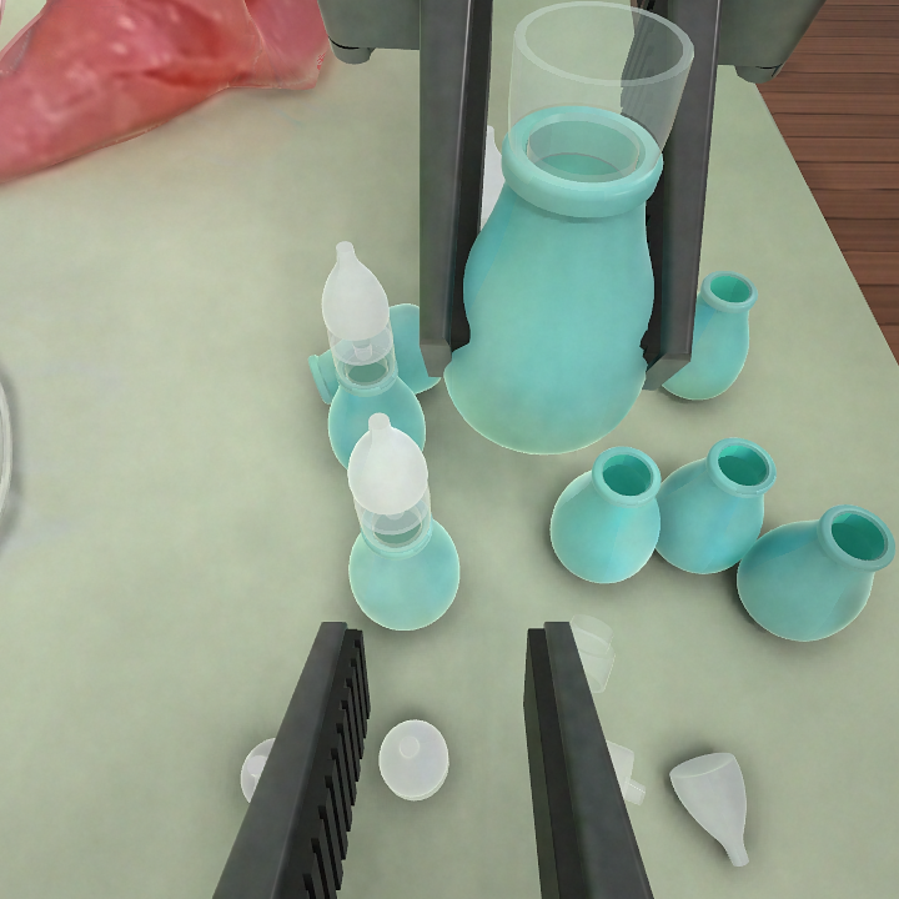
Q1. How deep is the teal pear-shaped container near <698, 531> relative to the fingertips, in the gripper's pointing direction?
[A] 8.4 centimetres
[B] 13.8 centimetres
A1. [A]

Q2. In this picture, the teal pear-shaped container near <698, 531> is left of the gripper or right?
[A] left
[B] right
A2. [B]

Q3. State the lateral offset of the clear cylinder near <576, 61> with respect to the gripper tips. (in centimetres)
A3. 1.8 centimetres right.

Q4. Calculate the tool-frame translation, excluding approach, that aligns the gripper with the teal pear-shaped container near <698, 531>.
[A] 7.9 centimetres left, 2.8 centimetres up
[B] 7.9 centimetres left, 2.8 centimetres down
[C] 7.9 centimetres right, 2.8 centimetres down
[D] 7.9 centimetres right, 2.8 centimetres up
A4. [C]

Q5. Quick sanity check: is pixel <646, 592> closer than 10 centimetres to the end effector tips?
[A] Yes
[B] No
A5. [B]

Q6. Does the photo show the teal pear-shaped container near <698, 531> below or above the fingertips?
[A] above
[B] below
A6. [A]

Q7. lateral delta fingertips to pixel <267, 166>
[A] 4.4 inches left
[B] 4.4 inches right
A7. [A]

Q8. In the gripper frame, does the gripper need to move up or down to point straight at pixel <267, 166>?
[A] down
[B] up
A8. [B]

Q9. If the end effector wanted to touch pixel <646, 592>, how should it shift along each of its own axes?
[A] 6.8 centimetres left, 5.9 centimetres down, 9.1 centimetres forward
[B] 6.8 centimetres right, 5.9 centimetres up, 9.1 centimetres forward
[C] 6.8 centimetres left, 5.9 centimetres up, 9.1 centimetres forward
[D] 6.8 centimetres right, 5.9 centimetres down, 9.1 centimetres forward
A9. [D]

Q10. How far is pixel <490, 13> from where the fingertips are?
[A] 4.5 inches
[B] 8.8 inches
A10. [A]

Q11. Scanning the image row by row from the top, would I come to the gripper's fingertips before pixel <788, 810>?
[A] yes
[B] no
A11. [A]

